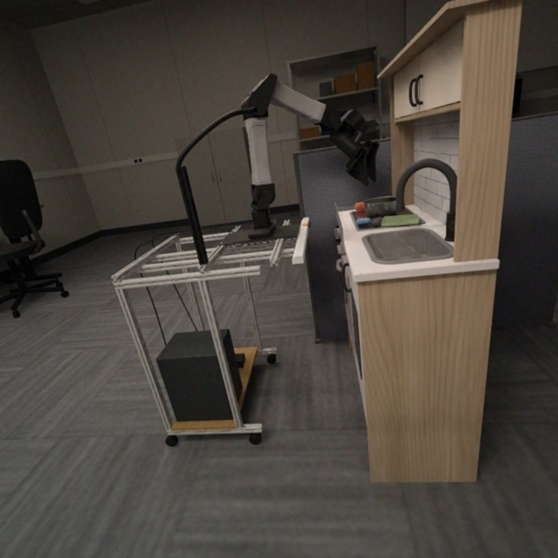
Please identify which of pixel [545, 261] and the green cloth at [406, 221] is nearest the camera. The green cloth at [406, 221]
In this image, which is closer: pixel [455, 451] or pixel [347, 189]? Pixel [455, 451]
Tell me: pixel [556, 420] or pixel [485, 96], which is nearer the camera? Pixel [485, 96]
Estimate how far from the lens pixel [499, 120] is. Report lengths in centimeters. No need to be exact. 58 centimeters
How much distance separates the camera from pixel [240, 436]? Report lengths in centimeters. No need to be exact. 117 centimeters
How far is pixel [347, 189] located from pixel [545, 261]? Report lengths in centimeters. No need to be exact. 88 centimeters
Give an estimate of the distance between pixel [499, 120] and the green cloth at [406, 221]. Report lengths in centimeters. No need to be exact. 41 centimeters
